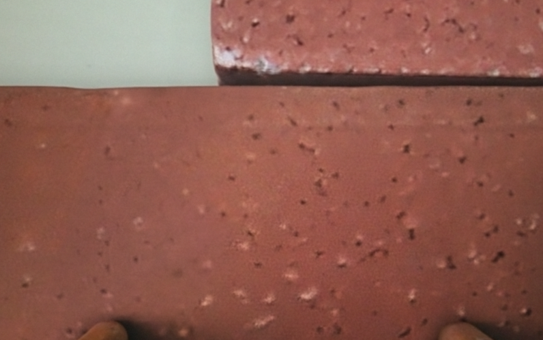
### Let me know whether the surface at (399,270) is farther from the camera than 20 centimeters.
No.

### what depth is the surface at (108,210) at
13 centimeters.

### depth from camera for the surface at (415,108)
13 centimeters.

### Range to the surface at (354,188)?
13 centimeters.

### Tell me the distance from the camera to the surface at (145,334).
12 centimeters.

